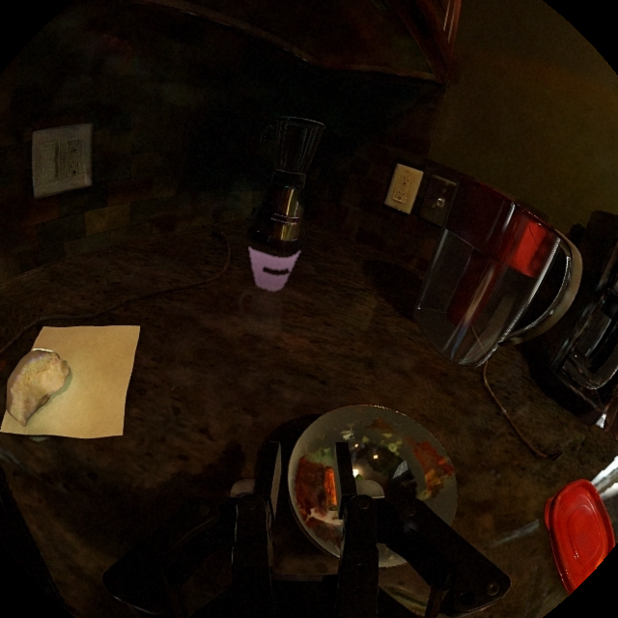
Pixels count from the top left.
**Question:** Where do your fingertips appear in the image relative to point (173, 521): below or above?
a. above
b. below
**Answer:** a

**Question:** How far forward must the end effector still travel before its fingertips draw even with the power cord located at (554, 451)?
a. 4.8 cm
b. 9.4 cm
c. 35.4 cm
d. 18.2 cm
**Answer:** a

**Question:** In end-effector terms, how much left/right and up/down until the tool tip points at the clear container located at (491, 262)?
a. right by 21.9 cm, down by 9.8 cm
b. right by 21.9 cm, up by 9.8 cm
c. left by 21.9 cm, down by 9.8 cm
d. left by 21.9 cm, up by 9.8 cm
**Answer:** b

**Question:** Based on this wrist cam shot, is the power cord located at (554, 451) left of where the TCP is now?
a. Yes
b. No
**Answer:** b

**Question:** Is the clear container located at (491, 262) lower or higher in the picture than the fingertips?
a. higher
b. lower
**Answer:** a

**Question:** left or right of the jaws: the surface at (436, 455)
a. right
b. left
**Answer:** a

